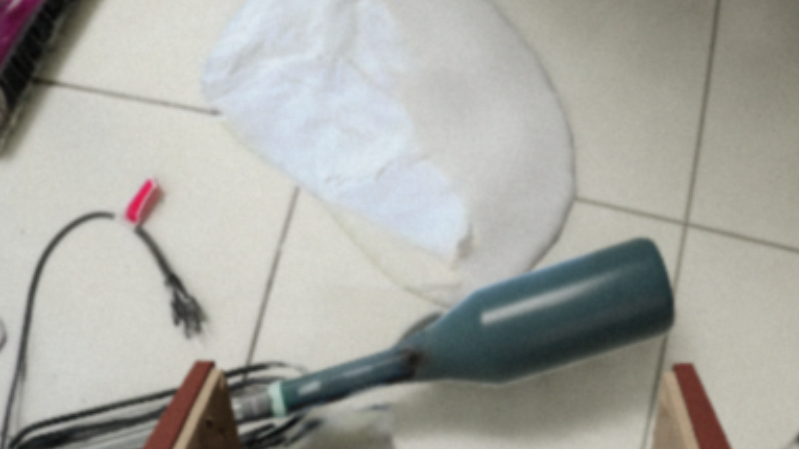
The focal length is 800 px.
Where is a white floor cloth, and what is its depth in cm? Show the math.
Position in the image: (382, 59)
Opposite edges: (323, 206), (500, 11)
Span in the image = sqrt((500 - 323)^2 + (206 - 11)^2) = 263 px
True span ≈ 30.1 cm
Distance = focal length * true span / span in the image = 800 * 30.1 / 263 = 91.6 cm
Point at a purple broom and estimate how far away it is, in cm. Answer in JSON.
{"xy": [7, 53], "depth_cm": 82.8}
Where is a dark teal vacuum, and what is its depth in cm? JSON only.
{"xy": [612, 320], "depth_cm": 70.9}
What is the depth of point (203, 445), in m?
0.121
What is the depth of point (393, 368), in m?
0.733
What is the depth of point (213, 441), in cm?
12.6
